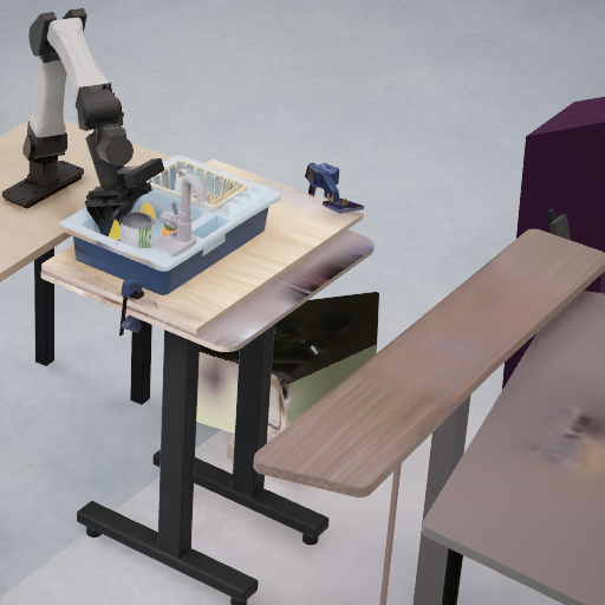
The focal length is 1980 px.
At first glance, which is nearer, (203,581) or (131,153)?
(131,153)

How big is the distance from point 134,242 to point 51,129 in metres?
0.40

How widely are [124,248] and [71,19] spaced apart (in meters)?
0.49

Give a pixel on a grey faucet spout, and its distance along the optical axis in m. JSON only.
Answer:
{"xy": [184, 212], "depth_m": 3.789}

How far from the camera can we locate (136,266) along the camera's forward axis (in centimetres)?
381.9

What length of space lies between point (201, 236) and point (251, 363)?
1.251 ft

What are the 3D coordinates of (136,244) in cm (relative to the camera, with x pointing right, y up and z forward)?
(-32.6, 11.5, 388.9)

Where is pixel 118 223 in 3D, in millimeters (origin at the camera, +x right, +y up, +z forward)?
(-364, 156, 3932)

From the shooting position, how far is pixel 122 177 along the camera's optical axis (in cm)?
386.6

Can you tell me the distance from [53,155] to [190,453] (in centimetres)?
71.1

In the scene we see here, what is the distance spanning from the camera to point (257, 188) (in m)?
4.01

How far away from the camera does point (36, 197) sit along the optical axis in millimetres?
4193

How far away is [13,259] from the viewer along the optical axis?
400.3 cm

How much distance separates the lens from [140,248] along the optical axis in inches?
149.88

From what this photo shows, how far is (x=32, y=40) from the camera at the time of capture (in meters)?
4.00

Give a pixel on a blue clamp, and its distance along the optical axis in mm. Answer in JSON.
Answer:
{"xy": [132, 286], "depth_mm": 3777}

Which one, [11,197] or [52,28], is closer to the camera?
[52,28]

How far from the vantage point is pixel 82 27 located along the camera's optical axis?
3930 mm
